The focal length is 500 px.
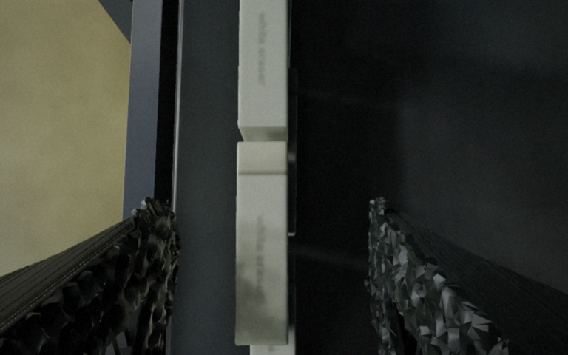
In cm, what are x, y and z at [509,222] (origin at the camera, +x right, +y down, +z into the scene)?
(6.2, 1.2, 13.7)

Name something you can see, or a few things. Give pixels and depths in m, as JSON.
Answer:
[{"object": "white eraser", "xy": [268, 242], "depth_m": 0.102}]

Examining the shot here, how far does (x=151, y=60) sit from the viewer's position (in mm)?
156

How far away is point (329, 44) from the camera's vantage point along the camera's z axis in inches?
5.75

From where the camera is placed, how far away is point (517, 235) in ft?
0.447

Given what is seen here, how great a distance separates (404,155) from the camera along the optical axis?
0.461ft

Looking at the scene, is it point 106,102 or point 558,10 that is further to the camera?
point 106,102

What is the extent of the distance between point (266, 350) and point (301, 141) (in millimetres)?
57

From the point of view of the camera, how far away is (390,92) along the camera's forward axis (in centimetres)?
14.3

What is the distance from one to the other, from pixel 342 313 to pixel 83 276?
84mm

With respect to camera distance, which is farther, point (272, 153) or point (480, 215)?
point (480, 215)

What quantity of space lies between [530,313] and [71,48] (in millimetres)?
1166

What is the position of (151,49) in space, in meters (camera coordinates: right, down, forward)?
(-0.041, -0.040, 0.156)

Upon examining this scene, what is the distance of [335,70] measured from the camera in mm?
145

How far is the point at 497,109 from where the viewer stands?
0.142 m

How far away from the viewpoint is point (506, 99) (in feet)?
0.468

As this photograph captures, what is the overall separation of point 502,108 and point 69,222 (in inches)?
39.65
